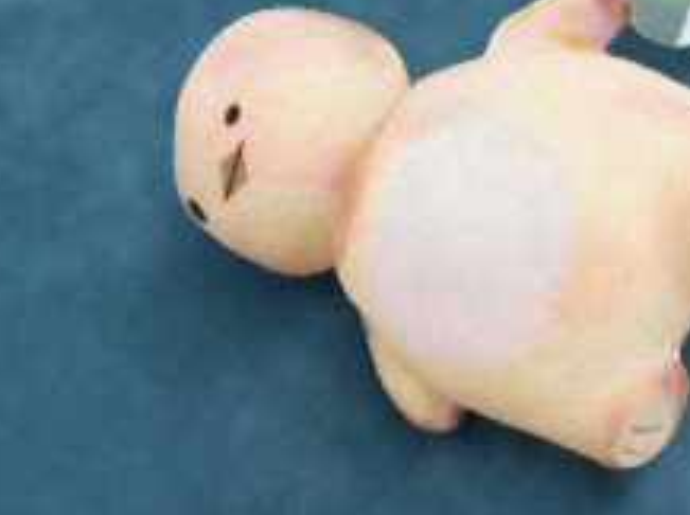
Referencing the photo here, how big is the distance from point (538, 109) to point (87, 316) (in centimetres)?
21.8

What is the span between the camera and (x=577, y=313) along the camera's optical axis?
0.955 feet

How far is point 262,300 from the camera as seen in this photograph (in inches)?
16.57

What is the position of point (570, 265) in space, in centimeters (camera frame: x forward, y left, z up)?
(28.8, -6.4, -0.2)

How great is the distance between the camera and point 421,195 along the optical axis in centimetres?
30.7

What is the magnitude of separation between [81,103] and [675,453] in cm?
29.8

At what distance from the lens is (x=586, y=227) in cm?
28.7

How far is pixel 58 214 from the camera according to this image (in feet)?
1.503

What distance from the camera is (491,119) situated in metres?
0.304

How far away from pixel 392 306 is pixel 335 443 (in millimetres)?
90

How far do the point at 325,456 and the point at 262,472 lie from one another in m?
0.024

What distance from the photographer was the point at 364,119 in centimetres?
34.8

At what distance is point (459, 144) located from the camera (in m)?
0.305

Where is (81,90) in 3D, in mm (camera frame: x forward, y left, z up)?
(485, 114, 72)

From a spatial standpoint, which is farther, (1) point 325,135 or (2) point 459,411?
(2) point 459,411

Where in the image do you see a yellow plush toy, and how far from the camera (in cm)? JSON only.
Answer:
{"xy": [586, 249], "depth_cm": 28.7}
